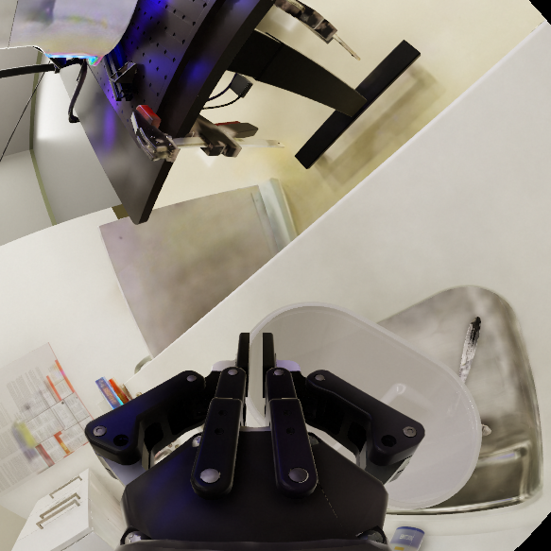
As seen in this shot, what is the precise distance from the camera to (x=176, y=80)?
9.27 inches

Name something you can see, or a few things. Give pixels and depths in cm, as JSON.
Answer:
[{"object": "white kitchen cabinet", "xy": [80, 512], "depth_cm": 47.7}, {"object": "table knife", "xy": [472, 335], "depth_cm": 28.0}]

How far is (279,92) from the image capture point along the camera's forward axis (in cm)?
96.2

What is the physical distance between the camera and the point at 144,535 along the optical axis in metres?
0.04

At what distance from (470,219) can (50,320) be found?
2019 millimetres

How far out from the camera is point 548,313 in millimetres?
122

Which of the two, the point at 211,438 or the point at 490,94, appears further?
the point at 490,94

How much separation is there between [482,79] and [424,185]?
87 mm

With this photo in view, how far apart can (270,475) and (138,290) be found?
709 mm

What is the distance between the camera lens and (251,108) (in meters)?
1.06

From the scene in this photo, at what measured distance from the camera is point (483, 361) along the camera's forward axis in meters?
0.28

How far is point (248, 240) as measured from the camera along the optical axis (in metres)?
1.04

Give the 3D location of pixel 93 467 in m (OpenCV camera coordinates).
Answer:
(-1.082, 1.205, 1.050)

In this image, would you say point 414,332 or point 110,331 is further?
point 110,331

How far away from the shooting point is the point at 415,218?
0.16 metres

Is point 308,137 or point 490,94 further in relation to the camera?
point 308,137

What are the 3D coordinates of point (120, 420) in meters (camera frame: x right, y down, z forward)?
(-0.056, 0.055, 0.077)

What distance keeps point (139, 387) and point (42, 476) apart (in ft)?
3.91
